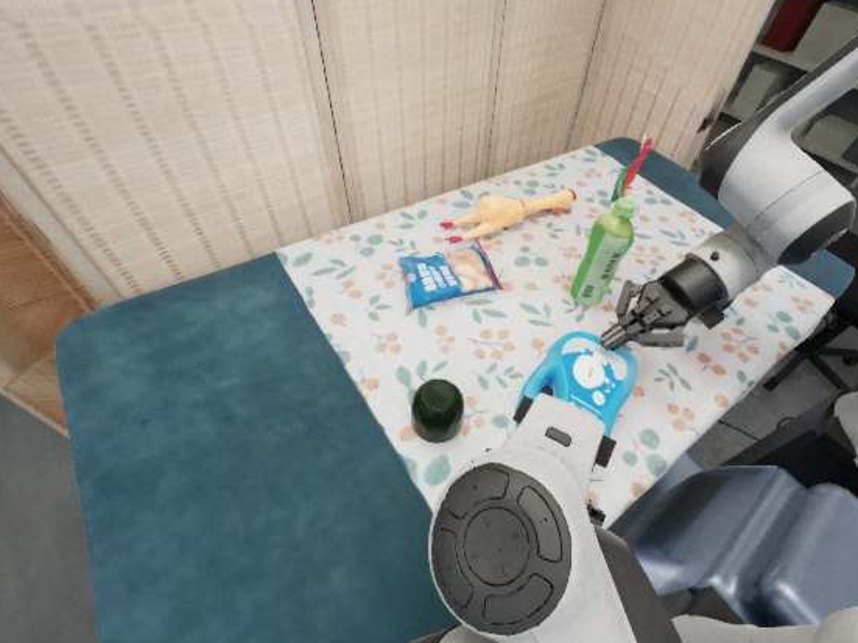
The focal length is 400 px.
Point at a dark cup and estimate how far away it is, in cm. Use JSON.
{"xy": [432, 416], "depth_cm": 53.1}
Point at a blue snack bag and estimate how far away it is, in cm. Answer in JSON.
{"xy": [449, 277], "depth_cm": 74.2}
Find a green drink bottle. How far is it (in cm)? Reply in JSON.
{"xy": [600, 262], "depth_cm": 68.8}
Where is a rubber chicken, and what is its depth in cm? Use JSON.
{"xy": [495, 207], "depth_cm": 84.9}
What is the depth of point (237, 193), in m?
0.762
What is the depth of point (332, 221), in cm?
96.1
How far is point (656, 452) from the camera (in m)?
0.594
